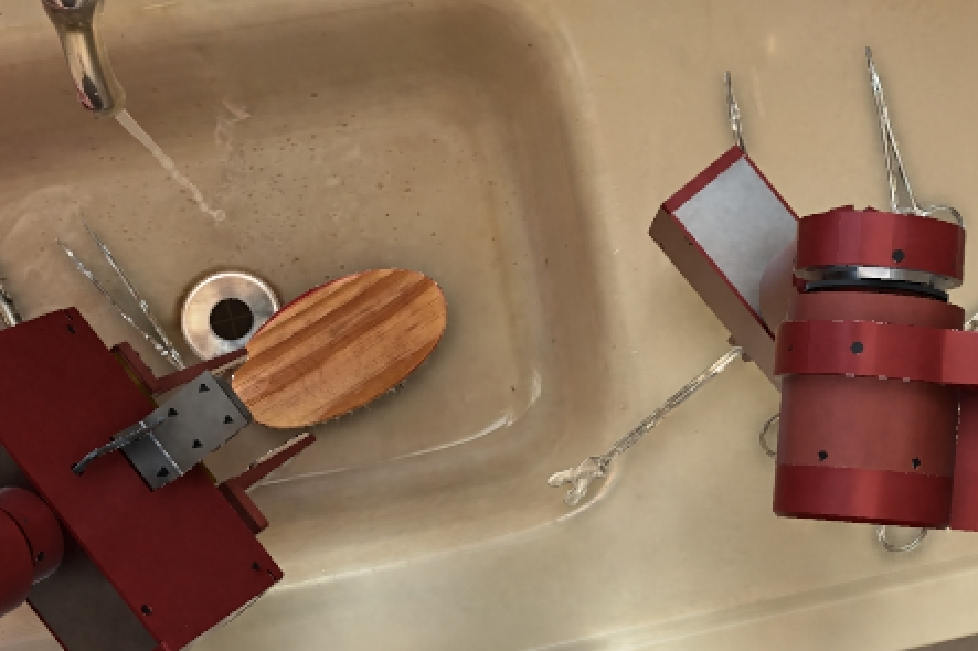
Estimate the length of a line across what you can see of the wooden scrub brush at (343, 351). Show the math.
Actual span ≈ 7.5 cm
Edges: (304, 292), (376, 399)
Apparent span = √((376 − 304)² + (399 − 292)²) = 129 px
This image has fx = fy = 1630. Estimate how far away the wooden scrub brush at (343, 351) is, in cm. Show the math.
Depth = focal length × actual span ÷ apparent span = 1630 × 7.5 ÷ 129 = 94.8 cm
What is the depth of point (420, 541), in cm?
89.1
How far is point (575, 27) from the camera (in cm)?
92.0
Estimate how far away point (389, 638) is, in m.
0.876
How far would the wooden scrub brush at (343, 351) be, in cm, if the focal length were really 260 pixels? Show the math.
Depth = focal length × actual span ÷ apparent span = 260 × 7.5 ÷ 129 = 15.1 cm
